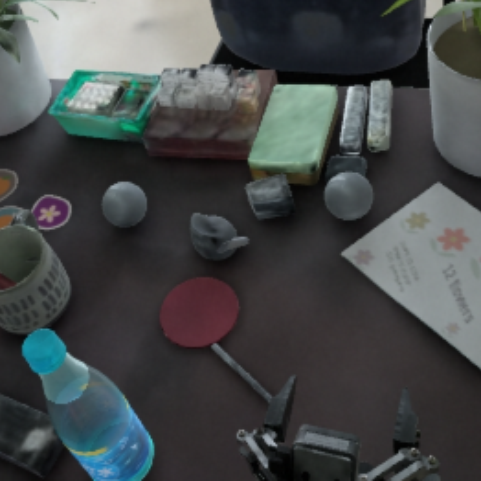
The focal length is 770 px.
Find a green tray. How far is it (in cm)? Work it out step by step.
Position in the image: (65, 98)
Edge pixels: (100, 137), (107, 71)
Span in pixels = sqrt((107 - 100)^2 + (137 - 71)^2) = 66 px
Physical span: about 10.1 cm
Depth = focal length * physical span / span in pixels = 770 * 10.1 / 66 = 117.8 cm
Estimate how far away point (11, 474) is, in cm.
78.5
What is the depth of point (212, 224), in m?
0.904
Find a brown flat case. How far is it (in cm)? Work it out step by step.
Position in the image: (180, 131)
Edge pixels: (150, 114), (263, 114)
Span in pixels = 263 - 150 = 113 px
Physical span: about 15.9 cm
Depth = focal length * physical span / span in pixels = 770 * 15.9 / 113 = 108.3 cm
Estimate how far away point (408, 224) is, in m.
0.871
